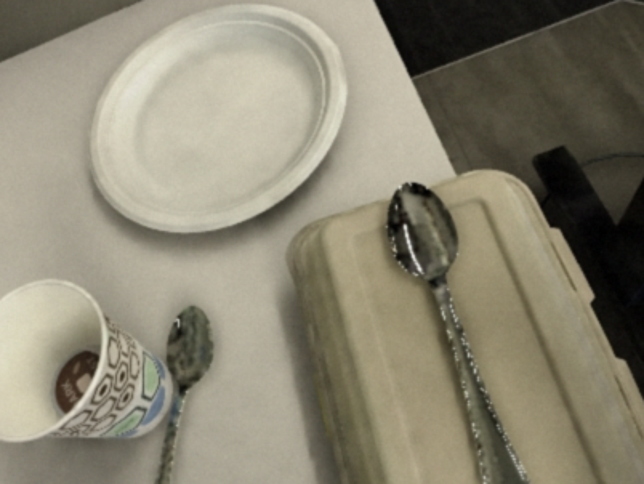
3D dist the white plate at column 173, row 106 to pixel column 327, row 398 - 30.2 cm
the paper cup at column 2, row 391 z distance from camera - 32.6 cm
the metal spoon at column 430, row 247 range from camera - 32.1 cm
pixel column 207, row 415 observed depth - 38.6 cm
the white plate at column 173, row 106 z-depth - 50.7 cm
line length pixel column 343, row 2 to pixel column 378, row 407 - 37.2 cm
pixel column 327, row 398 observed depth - 34.1 cm
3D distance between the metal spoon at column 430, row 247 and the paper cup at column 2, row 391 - 26.1 cm
